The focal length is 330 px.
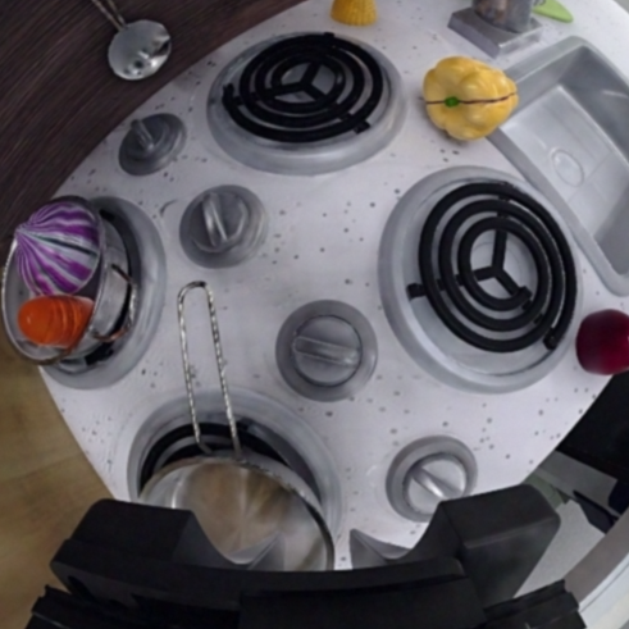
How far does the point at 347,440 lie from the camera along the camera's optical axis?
16.9 cm

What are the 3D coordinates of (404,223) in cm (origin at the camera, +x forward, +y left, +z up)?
(16.7, -4.7, 4.8)

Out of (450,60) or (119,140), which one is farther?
(119,140)

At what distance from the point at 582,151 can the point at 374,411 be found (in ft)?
1.127

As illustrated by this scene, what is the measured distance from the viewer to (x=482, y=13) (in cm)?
16.9

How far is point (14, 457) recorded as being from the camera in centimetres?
12.4

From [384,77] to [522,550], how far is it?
0.247 meters

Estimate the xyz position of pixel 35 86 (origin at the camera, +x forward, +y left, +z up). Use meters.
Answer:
(0.122, 0.173, 0.147)

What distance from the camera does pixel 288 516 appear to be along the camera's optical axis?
147mm

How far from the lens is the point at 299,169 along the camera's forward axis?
0.180 m

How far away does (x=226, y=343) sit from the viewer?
179 millimetres

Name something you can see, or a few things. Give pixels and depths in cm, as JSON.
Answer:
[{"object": "silver spoon", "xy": [150, 41], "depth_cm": 15.5}, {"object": "dark red toy food", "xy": [604, 349], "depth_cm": 13.8}, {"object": "yellow bell pepper", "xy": [451, 90], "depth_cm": 15.0}, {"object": "stove knob", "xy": [214, 226], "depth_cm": 16.5}, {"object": "silver pan", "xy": [232, 507], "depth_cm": 15.0}]

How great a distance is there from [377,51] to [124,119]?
0.641 ft

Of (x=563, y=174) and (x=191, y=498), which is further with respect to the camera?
(x=563, y=174)

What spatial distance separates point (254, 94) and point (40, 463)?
269mm

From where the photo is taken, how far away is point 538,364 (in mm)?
154

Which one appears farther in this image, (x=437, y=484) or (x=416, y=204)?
(x=416, y=204)

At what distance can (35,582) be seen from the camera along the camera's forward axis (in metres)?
0.081
